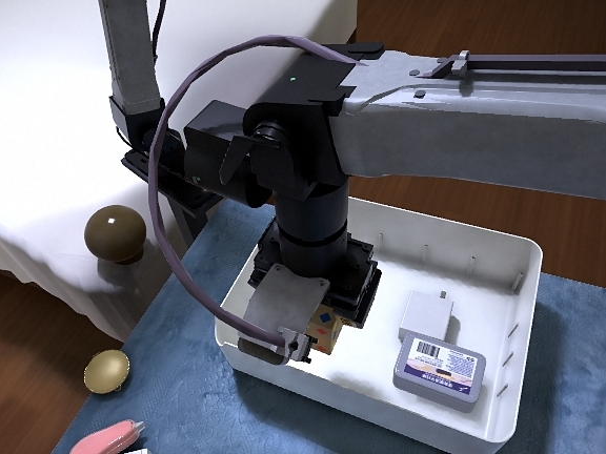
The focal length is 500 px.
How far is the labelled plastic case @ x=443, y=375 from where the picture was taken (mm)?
550 mm
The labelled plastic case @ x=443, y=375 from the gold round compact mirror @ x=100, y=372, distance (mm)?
404 mm
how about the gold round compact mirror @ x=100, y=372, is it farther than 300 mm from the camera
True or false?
true
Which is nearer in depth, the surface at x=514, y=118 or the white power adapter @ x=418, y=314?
the surface at x=514, y=118
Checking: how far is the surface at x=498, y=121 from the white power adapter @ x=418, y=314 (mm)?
406 mm
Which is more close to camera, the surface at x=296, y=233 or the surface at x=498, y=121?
the surface at x=498, y=121
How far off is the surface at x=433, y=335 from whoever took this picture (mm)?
587 mm
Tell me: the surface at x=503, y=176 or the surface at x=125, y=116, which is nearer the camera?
the surface at x=503, y=176
